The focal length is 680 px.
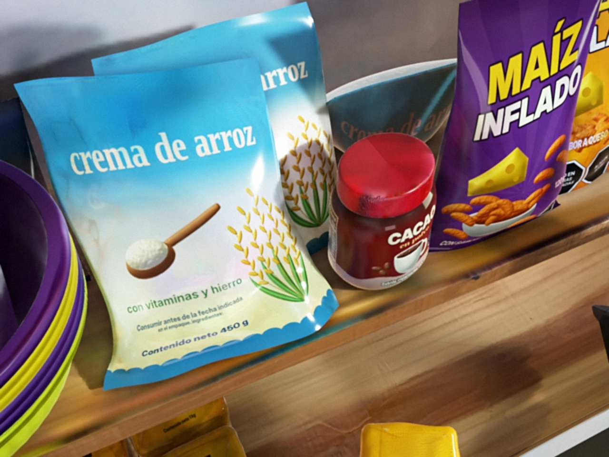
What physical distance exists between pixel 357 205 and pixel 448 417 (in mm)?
539

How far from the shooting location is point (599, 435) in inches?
81.92

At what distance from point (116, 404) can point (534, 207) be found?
367 millimetres

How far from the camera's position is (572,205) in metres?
0.62

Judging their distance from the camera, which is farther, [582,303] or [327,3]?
[582,303]

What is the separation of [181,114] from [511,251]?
301mm

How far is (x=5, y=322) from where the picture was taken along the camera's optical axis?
0.41 meters

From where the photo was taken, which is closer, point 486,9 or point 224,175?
point 486,9

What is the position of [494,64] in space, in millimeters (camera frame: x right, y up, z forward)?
(133, 115, 473)

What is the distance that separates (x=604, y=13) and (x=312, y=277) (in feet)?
1.05

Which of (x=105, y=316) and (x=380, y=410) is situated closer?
(x=105, y=316)

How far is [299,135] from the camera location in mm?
540

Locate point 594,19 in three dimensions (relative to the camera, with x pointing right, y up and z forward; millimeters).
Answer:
(217, 156, 505)

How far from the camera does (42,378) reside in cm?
37.5

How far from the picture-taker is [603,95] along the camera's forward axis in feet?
1.91

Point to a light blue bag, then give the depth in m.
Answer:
(188, 264), 0.492 m

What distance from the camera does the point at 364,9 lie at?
2.216ft

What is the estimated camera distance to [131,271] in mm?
481
